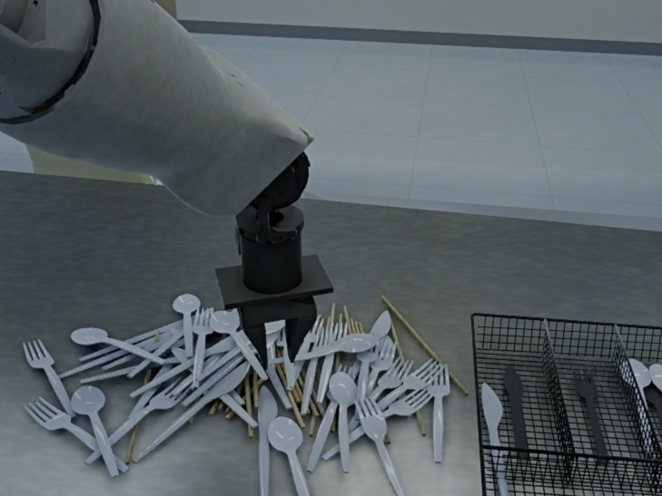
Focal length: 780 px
farthest of the black wire cutlery basket seen at 511,388 and pixel 251,150 = black wire cutlery basket seen at 511,388
farthest of the white plastic utensil seen at 331,409 and pixel 57,257 = pixel 57,257
farthest of pixel 389,268 and the white plastic fork seen at 136,418 = pixel 389,268
farthest of the white plastic spoon seen at 83,398 and pixel 1,251 = pixel 1,251
farthest of pixel 92,432 and pixel 449,266 = pixel 449,266
pixel 27,214 camera depth (m) = 1.27
the white plastic spoon seen at 83,398 / pixel 57,257 distance (m) = 0.34
